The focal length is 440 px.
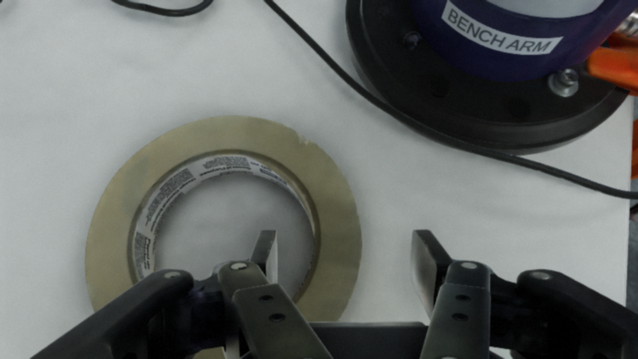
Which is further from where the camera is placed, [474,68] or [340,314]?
[474,68]

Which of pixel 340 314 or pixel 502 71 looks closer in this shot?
pixel 340 314

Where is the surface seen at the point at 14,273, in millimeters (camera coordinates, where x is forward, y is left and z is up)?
(202, 141, -44)

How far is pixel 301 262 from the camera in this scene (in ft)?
0.670

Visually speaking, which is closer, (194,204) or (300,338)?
(300,338)

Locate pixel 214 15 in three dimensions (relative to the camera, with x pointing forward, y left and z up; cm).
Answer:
(25.5, 6.1, 9.6)

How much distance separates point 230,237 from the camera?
0.208m

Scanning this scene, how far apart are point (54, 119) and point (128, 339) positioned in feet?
0.584

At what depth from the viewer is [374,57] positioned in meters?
0.228

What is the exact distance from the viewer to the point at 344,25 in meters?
0.252

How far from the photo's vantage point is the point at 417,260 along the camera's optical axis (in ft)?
0.523

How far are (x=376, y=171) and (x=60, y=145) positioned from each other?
0.164 meters

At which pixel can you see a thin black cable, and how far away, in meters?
(177, 13), 0.229 meters

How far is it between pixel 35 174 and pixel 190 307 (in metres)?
0.151

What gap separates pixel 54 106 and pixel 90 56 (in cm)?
3.5

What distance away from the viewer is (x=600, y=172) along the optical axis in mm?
220

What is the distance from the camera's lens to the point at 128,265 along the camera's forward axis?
179mm

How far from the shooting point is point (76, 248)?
0.677 feet
